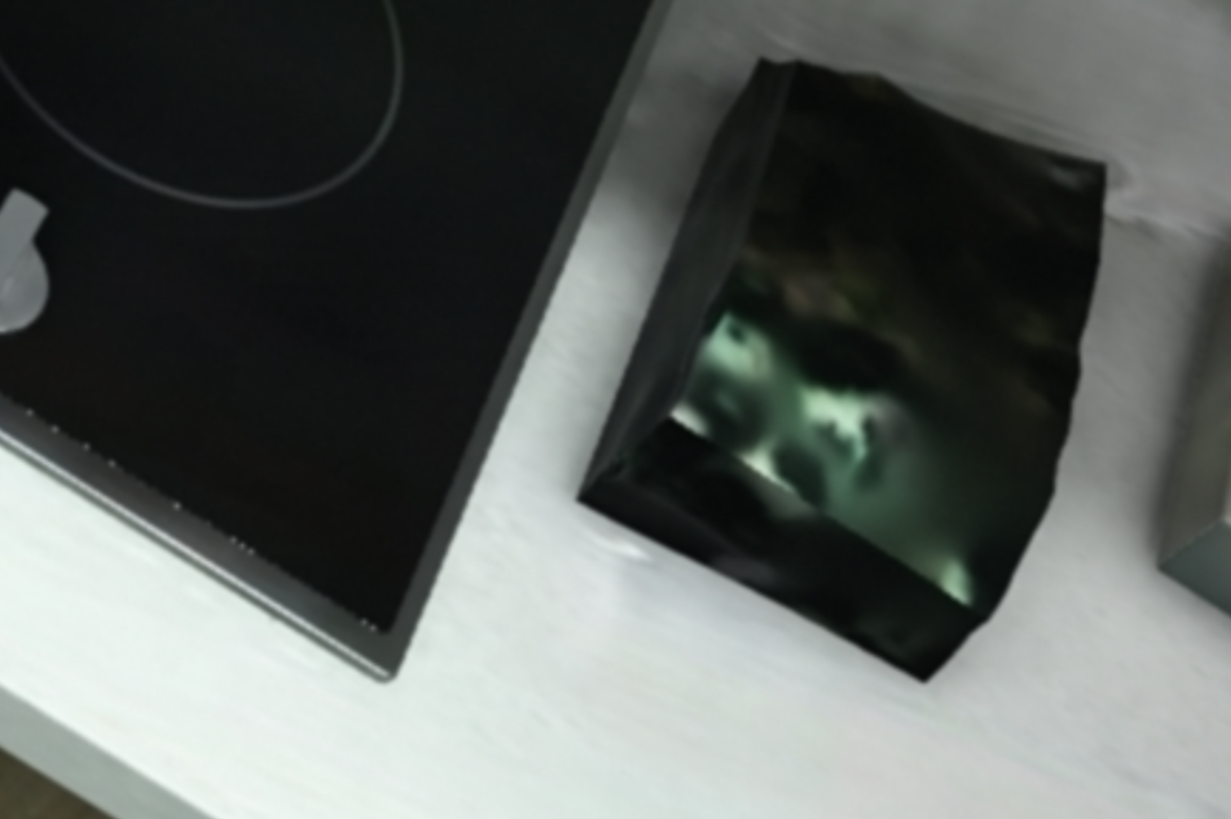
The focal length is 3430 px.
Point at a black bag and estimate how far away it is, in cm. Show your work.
Location: (863, 494)
Endpoints: (658, 284), (1065, 440)
Apparent size = sqrt((1065 - 658)^2 + (440 - 284)^2) = 436 px
True size ≈ 13.9 cm
Distance = focal length * true size / apparent size = 3430 * 13.9 / 436 = 109.4 cm
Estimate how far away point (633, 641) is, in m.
1.05
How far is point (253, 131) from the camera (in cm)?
109.2
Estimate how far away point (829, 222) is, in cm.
109.8
